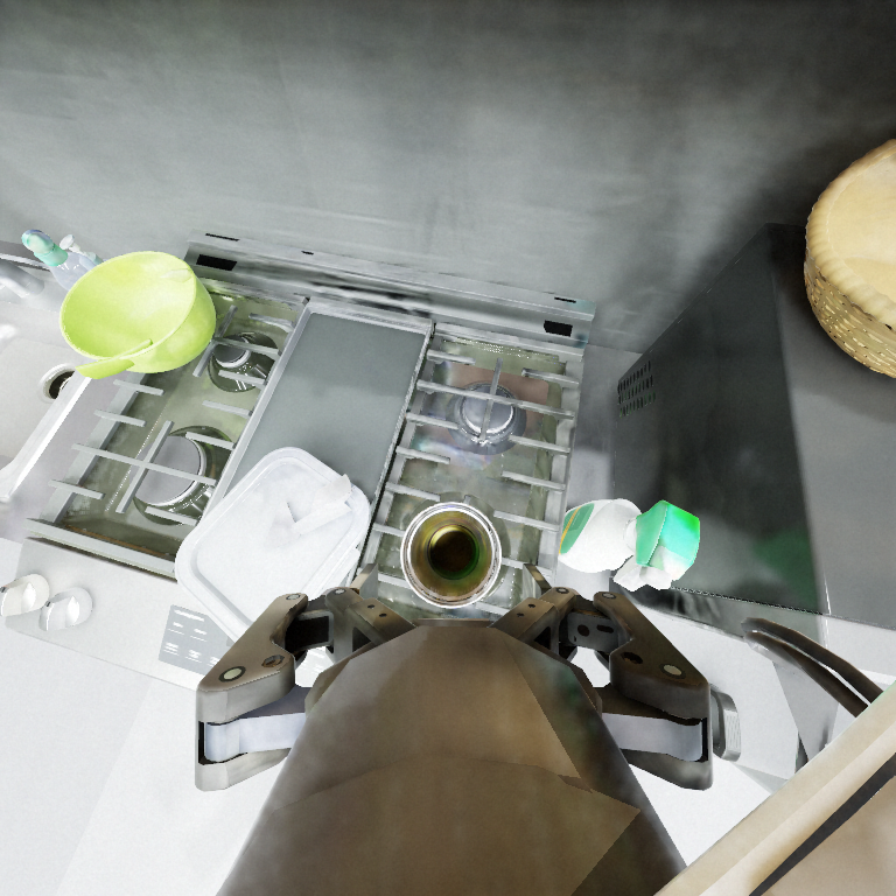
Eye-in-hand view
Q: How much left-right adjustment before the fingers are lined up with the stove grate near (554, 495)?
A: 15.3cm right
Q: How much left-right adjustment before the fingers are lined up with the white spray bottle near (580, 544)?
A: 16.1cm right
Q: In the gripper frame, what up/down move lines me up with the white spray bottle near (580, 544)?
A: 3.4cm down
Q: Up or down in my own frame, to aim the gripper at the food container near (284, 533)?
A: down
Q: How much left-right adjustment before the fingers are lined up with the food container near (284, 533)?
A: 19.6cm left
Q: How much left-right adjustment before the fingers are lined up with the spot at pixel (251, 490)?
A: 25.4cm left
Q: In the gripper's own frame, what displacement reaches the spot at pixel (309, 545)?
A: 16.6cm left, 3.2cm down and 17.1cm forward
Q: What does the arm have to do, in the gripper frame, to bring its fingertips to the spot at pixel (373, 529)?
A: 10.3cm left, 2.6cm down and 22.8cm forward
